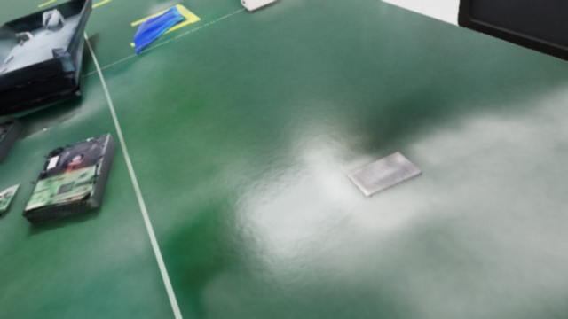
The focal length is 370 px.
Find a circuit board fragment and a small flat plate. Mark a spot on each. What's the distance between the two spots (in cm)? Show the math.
Circuit board fragment: at (10, 193), depth ≈ 57.8 cm
Small flat plate: at (371, 173), depth ≈ 45.9 cm
Gap across the image ≈ 53.8 cm
Depth gap = 57.8 − 45.9 = 11.9 cm
Distance = √(gap across the image² + depth gap²) = √(53.8² + 11.9²) = 55.1 cm
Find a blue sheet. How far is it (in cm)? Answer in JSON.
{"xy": [161, 23], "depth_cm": 99.8}
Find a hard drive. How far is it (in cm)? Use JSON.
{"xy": [58, 195], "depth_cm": 51.7}
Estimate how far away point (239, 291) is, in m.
0.38
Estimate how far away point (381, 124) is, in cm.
52.7
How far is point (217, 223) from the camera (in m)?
0.45
